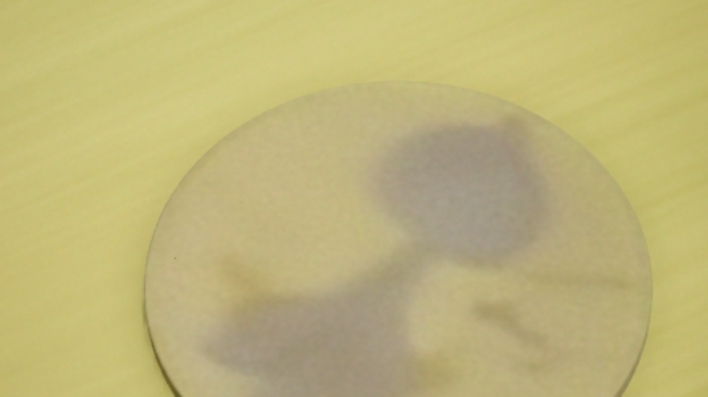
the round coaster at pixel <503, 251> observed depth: 47.6 centimetres.
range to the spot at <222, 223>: 48.1 centimetres.
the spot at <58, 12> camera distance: 51.8 centimetres.
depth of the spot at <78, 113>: 50.3 centimetres.
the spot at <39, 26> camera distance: 51.6 centimetres.
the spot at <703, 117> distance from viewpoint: 50.0 centimetres.
